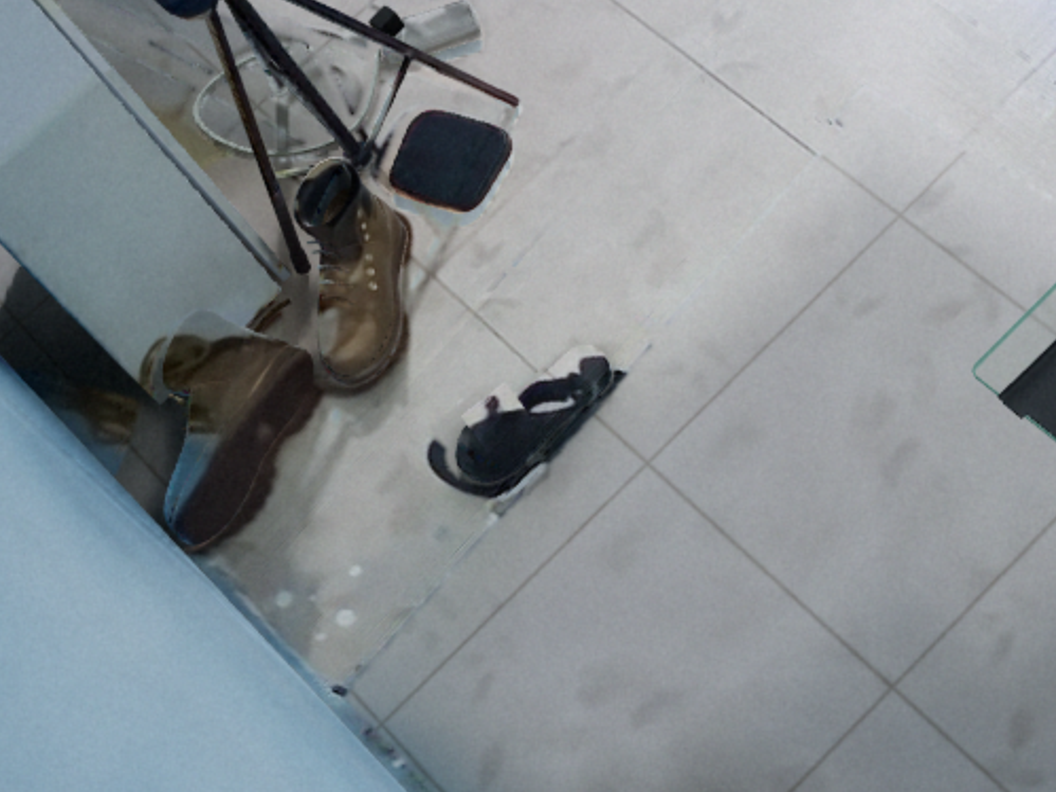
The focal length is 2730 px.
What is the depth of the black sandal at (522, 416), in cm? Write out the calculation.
True size ≈ 23.0 cm
Edges: (459, 466), (603, 353)
Size in pixels = √((603 − 459)² + (466 − 353)²) = 183 px
Depth = focal length × true size ÷ size in pixels = 2730 × 23.0 ÷ 183 = 343.1 cm
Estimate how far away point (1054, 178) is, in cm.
342.2
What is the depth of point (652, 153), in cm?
364.0
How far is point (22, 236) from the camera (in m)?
3.354
